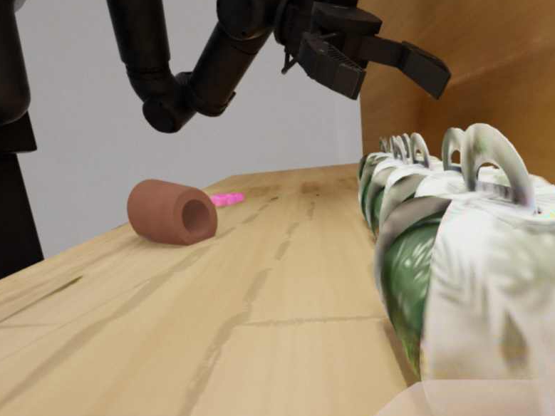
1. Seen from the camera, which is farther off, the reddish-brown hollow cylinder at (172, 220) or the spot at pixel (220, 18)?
The spot at pixel (220, 18)
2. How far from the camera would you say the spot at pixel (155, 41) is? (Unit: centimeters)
Roughly 62.6 centimetres
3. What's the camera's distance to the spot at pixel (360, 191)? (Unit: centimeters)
Roughly 36.0 centimetres
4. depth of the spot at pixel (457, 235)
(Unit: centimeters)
Roughly 9.3 centimetres
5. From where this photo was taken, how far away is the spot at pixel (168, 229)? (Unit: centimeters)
Roughly 33.4 centimetres
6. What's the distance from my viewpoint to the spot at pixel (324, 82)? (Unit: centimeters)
Roughly 36.1 centimetres
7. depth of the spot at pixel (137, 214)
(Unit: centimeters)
Roughly 35.3 centimetres
